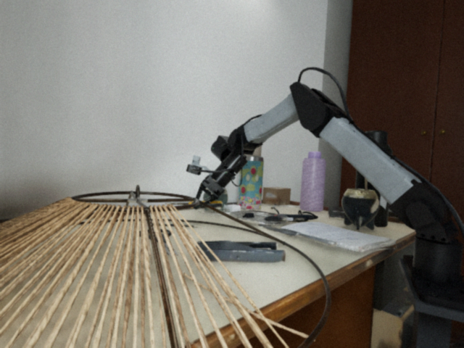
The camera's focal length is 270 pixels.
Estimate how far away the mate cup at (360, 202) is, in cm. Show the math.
Physical size ≈ 10.8 cm
Opposite edges: (360, 189), (360, 226)
Apparent size = 226 - 189 = 37 px
Distance = focal length × physical size / apparent size = 270 × 10.8 / 37 = 78.8 cm
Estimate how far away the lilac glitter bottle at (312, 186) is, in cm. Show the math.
Physical size ≈ 21.5 cm
Opposite edges: (311, 211), (314, 158)
Apparent size = √((314 - 311)² + (211 - 158)²) = 53 px
Distance = focal length × physical size / apparent size = 270 × 21.5 / 53 = 109.5 cm
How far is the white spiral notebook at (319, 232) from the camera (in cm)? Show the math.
Physical size ≈ 22.7 cm
Opposite edges: (286, 225), (380, 247)
Apparent size = √((380 - 286)² + (247 - 225)²) = 97 px
Distance = focal length × physical size / apparent size = 270 × 22.7 / 97 = 63.2 cm
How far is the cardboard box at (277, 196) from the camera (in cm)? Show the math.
Physical size ≈ 12.4 cm
Opposite edges: (263, 196), (289, 196)
Apparent size = 289 - 263 = 26 px
Distance = focal length × physical size / apparent size = 270 × 12.4 / 26 = 128.8 cm
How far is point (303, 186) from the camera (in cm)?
110.7
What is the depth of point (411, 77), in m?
1.521
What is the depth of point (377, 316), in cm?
65.8
